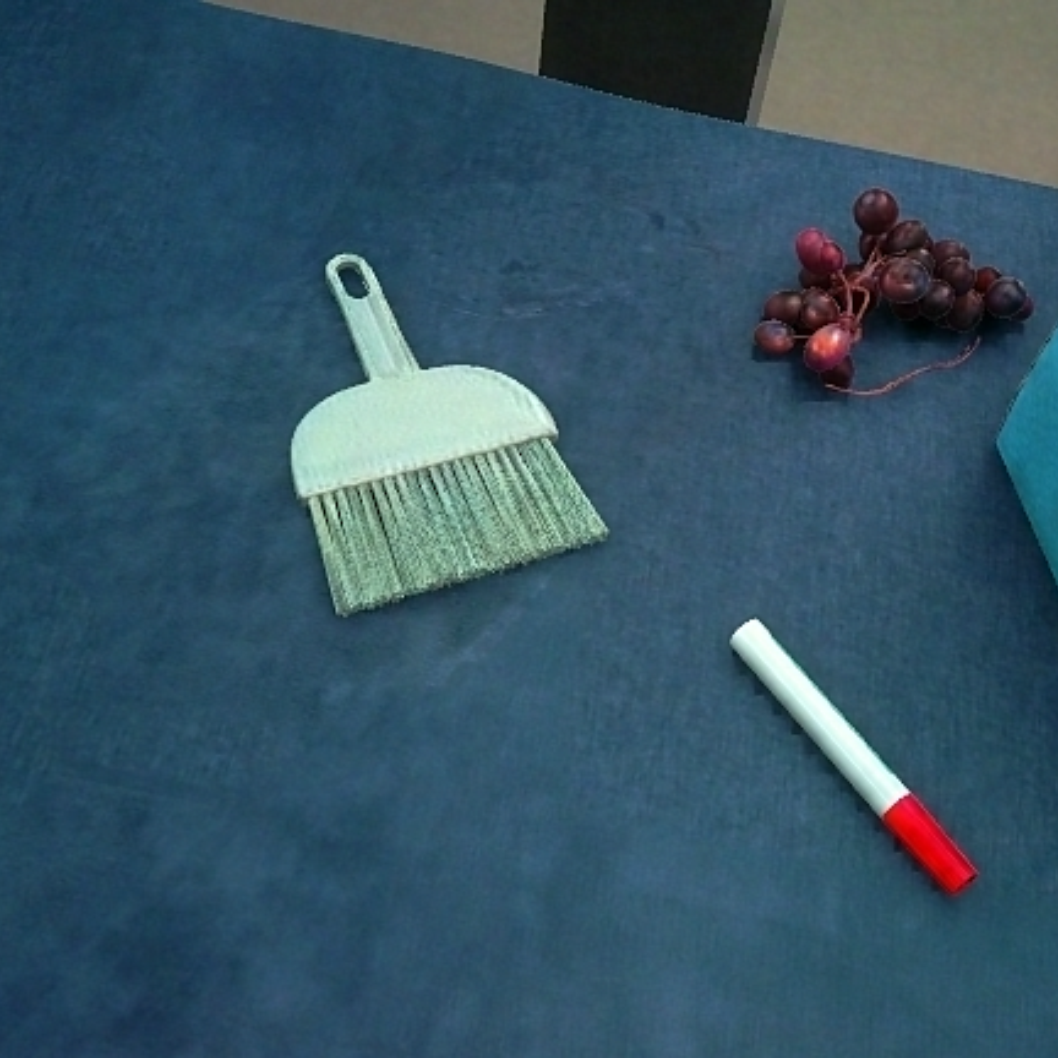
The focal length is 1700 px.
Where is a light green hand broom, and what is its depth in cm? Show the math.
Pixel: (491, 405)
Edge pixels: (291, 459), (518, 382)
Span in pixels = sqrt((518 - 291)^2 + (459 - 382)^2) = 240 px
Physical span ≈ 10.8 cm
Distance from the camera = focal length * physical span / span in pixels = 1700 * 10.8 / 240 = 76.5 cm
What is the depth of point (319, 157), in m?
0.844
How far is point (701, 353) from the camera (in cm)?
81.3
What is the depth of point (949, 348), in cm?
84.2
